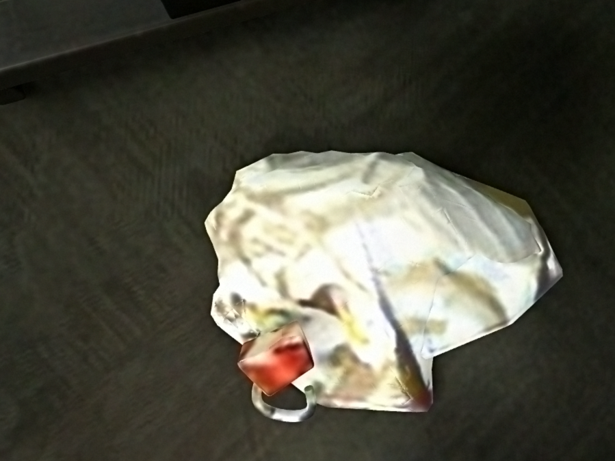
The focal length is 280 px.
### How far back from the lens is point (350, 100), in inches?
I'd estimate 16.0 inches.

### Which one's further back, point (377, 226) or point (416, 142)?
Point (416, 142) lies farther out.

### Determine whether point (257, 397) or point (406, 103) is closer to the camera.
Point (257, 397) is in front.

